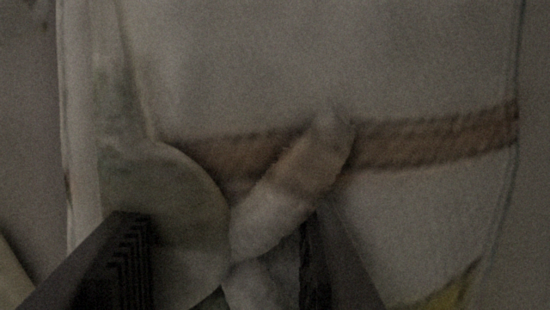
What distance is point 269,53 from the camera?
11.9cm

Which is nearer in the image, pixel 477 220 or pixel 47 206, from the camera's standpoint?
pixel 477 220

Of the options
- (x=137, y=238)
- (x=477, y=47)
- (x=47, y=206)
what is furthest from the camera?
(x=47, y=206)

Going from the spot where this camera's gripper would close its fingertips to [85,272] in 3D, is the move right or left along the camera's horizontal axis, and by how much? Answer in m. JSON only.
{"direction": "left", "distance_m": 0.018}

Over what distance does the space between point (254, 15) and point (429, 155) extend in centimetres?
4.4

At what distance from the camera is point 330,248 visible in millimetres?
98

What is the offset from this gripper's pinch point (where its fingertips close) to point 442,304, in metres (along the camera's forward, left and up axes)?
(0.010, -0.045, -0.012)

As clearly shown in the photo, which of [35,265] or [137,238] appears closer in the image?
[137,238]

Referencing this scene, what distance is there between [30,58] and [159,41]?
0.330 ft

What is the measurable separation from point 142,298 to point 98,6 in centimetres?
5.6

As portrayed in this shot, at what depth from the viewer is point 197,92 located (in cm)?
11.9

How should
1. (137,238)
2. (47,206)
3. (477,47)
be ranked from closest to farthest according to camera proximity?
(137,238) → (477,47) → (47,206)

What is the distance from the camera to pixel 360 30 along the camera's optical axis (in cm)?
11.8

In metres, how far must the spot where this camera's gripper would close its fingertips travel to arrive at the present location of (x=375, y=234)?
0.030

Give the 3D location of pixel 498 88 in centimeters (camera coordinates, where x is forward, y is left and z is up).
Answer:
(12.7, -4.5, 1.3)

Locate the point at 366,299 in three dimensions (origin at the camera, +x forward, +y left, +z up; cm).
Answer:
(8.1, -1.2, -1.8)

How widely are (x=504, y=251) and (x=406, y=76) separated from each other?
4.6 cm

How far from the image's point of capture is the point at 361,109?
0.120 metres

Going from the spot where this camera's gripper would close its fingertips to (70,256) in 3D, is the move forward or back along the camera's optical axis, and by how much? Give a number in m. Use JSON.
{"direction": "back", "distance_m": 0.031}

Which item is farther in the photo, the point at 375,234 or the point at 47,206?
the point at 47,206

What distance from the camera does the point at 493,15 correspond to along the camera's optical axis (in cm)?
12.4

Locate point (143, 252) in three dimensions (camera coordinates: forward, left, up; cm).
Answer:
(10.9, 2.3, -1.7)

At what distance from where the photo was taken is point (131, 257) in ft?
0.330

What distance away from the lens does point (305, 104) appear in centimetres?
12.0

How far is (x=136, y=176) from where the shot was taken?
4.46 inches

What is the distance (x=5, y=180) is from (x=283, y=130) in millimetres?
131

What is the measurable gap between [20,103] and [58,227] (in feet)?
0.142
